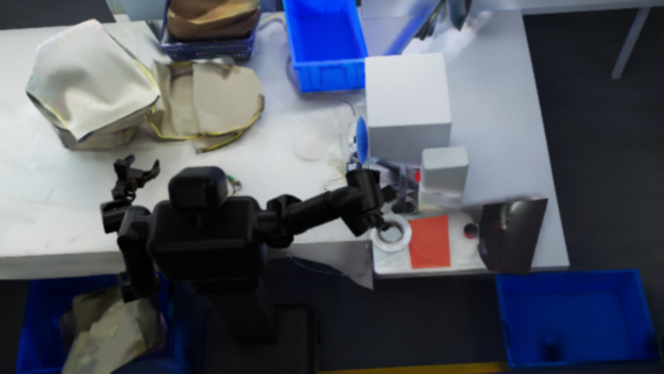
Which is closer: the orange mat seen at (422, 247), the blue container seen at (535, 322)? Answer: orange mat
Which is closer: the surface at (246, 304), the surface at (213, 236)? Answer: surface at (213, 236)
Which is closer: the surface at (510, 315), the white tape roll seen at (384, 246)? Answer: white tape roll seen at (384, 246)
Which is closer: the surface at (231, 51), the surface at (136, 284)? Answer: surface at (136, 284)
